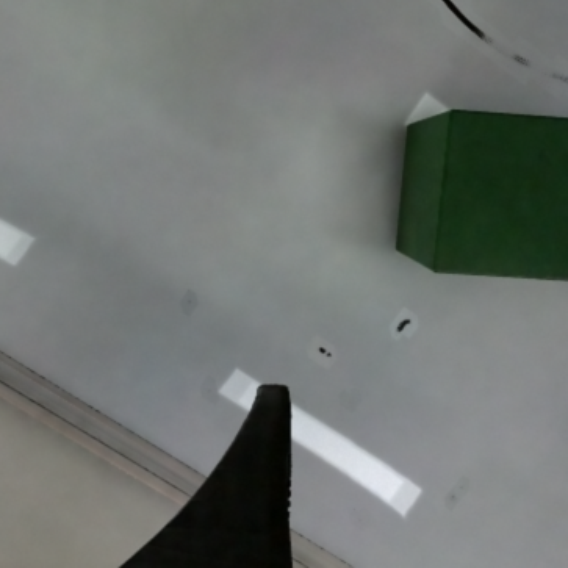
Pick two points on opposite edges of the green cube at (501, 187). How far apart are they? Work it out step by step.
Actual size ~ 5.0 cm
Edges: (495, 276), (507, 112)
Size in the image = sqrt((507 - 495)**2 + (276 - 112)**2) = 164 px
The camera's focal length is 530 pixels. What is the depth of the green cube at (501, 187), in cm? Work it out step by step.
Depth = focal length * actual size / size in the image = 530 * 5.0 / 164 = 16.2 cm
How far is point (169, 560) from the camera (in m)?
0.060
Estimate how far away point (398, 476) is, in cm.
23.5
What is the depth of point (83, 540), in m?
0.254
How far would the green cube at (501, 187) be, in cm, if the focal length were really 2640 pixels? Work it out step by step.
Depth = focal length * actual size / size in the image = 2640 * 5.0 / 164 = 80.5 cm
